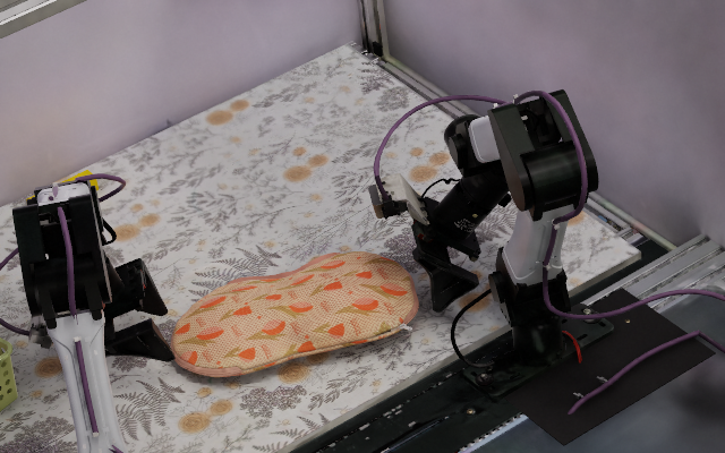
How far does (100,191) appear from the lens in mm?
3221

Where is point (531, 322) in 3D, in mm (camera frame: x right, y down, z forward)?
(211, 119, 2767)

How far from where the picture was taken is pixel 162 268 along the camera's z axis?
3060mm

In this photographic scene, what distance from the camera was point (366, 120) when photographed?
3.29 m

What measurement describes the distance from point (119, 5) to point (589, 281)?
79.7 centimetres

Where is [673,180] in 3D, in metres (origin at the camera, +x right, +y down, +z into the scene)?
(0.418, -0.062, 2.989)

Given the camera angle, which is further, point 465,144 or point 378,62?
point 378,62

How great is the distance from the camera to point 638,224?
3.09m

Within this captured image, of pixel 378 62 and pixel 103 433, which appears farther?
pixel 378 62

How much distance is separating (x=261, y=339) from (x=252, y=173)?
424 mm

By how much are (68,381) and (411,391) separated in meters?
0.51

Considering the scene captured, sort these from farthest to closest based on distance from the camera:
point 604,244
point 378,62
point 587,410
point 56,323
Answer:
point 378,62 → point 604,244 → point 587,410 → point 56,323

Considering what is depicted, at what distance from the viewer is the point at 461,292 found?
287.4 centimetres

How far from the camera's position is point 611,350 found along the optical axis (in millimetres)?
2815

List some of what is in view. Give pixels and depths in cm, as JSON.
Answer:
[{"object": "peach patterned bag", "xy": [304, 305], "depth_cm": 288.5}]

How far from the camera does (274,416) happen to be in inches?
110.04

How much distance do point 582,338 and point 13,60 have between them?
2.971ft

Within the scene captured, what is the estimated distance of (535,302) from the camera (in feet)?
9.13
